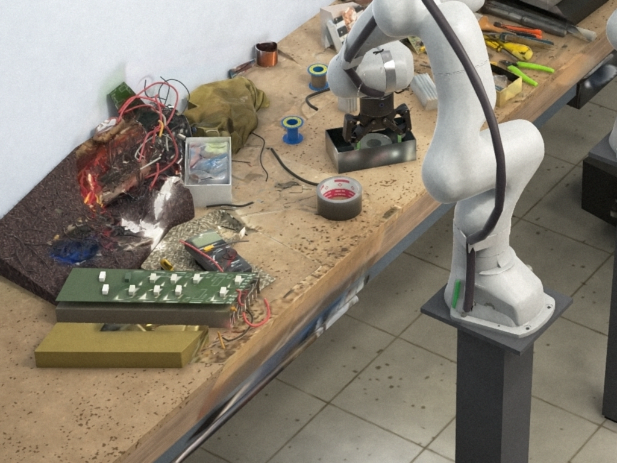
Input: Work out how far the tape roll at pixel (344, 213) is from the camera's viewpoint. No need to be exact.
Output: 4.3 m
Input: Compute the norm of the vector from the gold-yellow box at pixel (125, 346) to the tape roll at pixel (344, 213). No need to be exact.
Output: 0.6 m
Input: What's the range from the camera to the gold-yellow box at pixel (125, 346)? No need to be exact.
Output: 4.0 m
Input: Determine whether the spot at (436, 381) is located at a distance greater than 10 m from the camera.
Output: no
Input: what depth is the spot at (248, 429) at
No need to be exact.
Output: 5.0 m
Input: What's the camera depth reading for the spot at (119, 372)? No need to be exact.
Output: 4.0 m
Input: Guess how far the spot at (202, 450) is from the lens. No need to be exact.
Output: 4.9 m
Input: Give me the range from the camera to the spot at (131, 225). No need to be exact.
Output: 4.3 m
